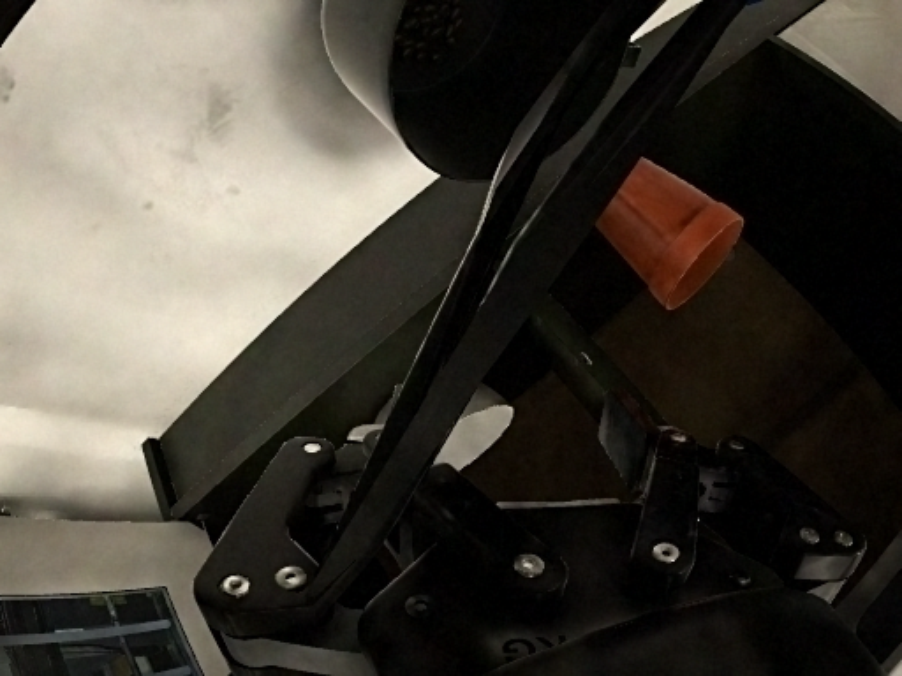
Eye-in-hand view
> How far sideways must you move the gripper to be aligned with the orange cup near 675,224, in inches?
4.1 inches to the right
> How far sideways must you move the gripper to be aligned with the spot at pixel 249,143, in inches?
4.8 inches to the left
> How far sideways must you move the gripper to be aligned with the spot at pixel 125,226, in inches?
7.4 inches to the left
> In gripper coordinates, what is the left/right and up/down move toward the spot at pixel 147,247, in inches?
7.2 inches to the left, 2.4 inches up
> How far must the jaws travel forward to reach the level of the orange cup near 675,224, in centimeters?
Around 7.5 centimeters
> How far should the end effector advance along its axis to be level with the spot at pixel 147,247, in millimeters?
Around 62 millimeters
